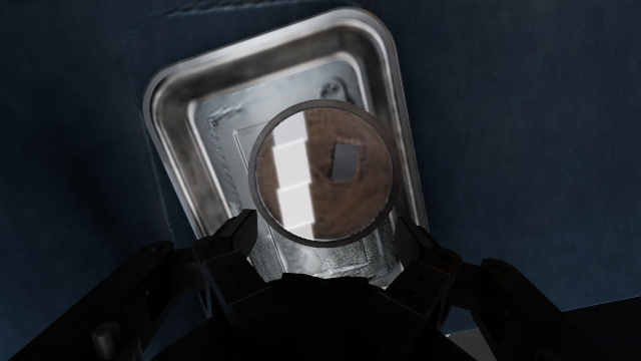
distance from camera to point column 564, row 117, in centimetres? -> 18 cm
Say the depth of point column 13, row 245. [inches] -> 9 in
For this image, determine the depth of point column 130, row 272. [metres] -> 0.08 m
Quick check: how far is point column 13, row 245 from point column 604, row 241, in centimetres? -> 54 cm
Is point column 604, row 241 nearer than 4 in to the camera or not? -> nope
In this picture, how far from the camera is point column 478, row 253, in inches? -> 8 in
